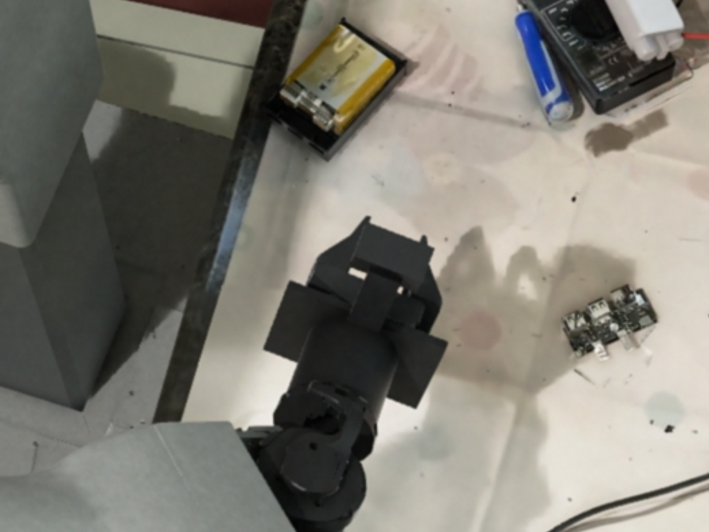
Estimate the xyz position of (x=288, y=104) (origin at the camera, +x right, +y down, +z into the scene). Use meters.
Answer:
(-0.047, -0.116, 1.597)

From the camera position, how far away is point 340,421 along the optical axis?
4.225 ft

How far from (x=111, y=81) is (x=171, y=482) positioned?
4.407 feet

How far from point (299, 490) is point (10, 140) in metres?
0.434

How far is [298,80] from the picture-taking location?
1577 mm

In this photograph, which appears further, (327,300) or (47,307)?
(47,307)

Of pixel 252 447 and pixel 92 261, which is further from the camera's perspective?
pixel 92 261

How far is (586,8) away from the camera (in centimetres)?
159.8

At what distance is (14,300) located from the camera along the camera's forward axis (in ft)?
6.015

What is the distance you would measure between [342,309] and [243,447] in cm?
13.3

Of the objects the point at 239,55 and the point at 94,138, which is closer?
the point at 94,138

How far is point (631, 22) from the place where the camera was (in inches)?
61.67

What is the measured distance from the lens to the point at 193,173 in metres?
2.139

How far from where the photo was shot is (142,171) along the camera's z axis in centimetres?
214.1

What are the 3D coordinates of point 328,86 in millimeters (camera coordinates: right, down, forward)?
(-18, -127, 1574)

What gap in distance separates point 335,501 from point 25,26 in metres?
0.450

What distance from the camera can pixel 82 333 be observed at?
6.415 feet
